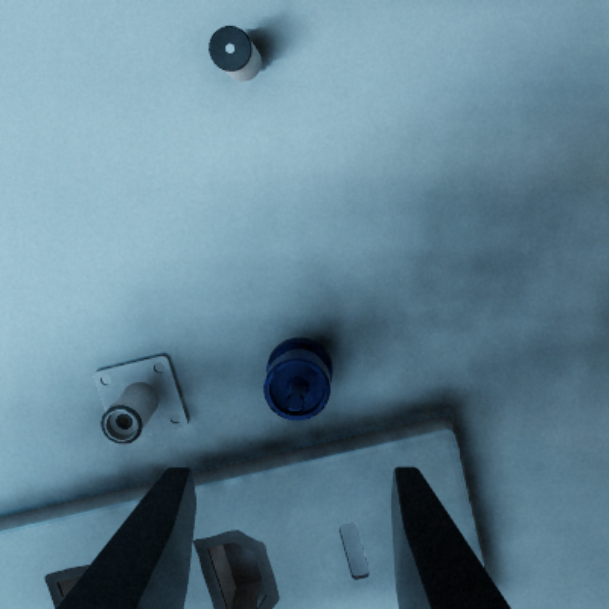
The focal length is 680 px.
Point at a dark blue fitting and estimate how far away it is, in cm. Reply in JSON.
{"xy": [291, 378], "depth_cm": 14.0}
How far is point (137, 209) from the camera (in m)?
0.146
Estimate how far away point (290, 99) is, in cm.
14.1
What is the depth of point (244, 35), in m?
0.121
